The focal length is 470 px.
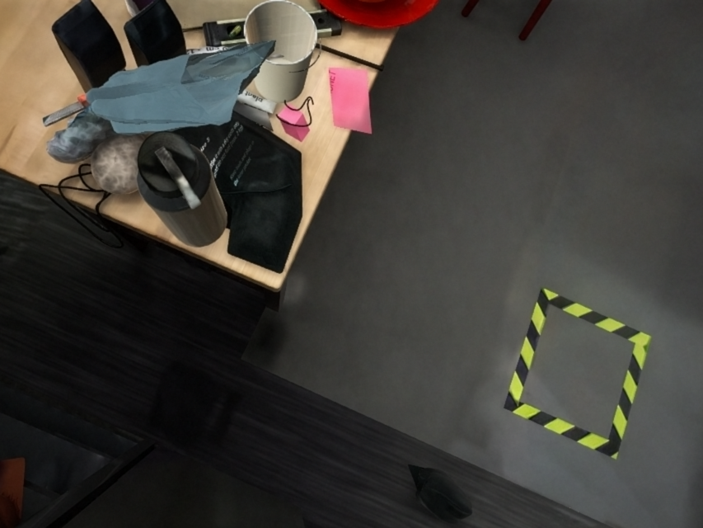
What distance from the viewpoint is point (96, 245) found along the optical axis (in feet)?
5.169

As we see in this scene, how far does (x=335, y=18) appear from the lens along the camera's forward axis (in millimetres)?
761

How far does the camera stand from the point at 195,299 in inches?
63.14

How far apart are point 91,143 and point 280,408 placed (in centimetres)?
118.7

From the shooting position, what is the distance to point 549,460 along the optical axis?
67.93 inches

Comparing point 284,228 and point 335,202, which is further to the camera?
point 335,202

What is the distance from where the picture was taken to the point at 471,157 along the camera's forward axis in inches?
74.73

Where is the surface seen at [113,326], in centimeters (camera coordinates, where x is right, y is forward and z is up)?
(-80.5, 153.9, -21.0)

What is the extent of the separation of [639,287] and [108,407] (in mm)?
2023

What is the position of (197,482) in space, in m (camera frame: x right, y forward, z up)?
(-0.442, 1.315, -0.623)

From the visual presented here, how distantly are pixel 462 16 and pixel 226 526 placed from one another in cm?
206.5

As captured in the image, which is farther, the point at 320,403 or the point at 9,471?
the point at 320,403

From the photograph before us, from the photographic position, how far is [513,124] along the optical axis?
195.9 cm

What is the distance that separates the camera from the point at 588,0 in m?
2.149

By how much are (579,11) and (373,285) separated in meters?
1.568

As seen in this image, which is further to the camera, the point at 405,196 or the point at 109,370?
the point at 405,196

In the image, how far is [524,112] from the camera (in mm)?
1980
